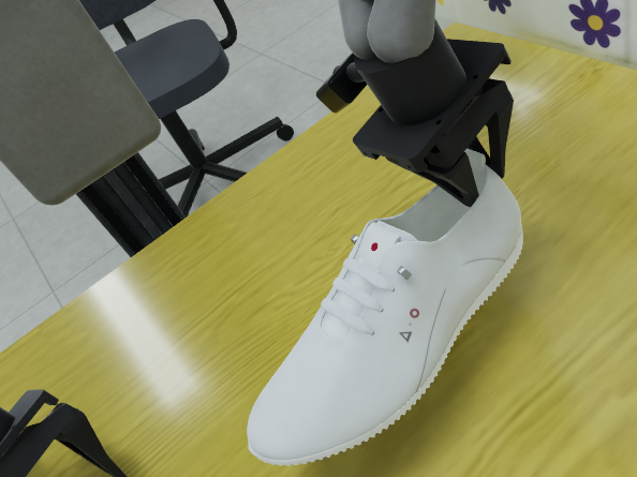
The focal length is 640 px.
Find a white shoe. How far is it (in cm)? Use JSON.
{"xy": [339, 368], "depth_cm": 41.3}
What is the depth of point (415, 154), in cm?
38.7
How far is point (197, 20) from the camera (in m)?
1.959
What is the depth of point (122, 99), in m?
0.738
